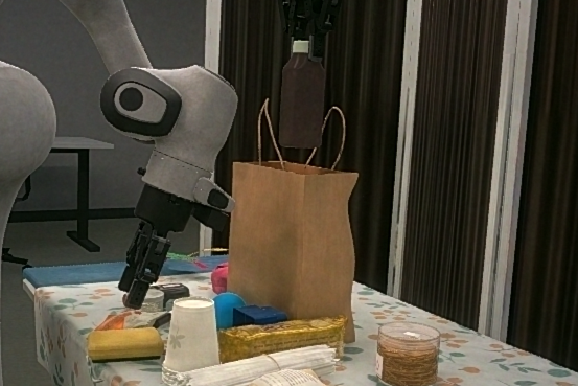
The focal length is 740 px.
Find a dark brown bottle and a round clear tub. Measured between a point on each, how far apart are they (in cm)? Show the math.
Dark brown bottle: at (297, 91), depth ≈ 110.4 cm
Round clear tub: at (415, 363), depth ≈ 95.6 cm
Difference in the image plane ≈ 40.6 cm
Depth difference = 110.4 - 95.6 = 14.8 cm
Total distance = sqrt(difference in the image plane^2 + depth difference^2) = sqrt(40.6^2 + 14.8^2) = 43.2 cm
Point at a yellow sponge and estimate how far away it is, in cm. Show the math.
Pixel: (114, 341)
Opposite edges: (87, 347), (163, 343)
Apparent size = sqrt((163 - 87)^2 + (347 - 343)^2) = 76 px
Real size ≈ 10.0 cm
Depth = focal length * real size / apparent size = 740 * 10.0 / 76 = 97.4 cm
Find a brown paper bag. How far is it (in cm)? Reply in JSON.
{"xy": [283, 206], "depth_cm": 110.0}
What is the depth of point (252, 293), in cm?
116.5
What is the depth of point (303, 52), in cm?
111.0
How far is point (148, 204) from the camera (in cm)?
100.2
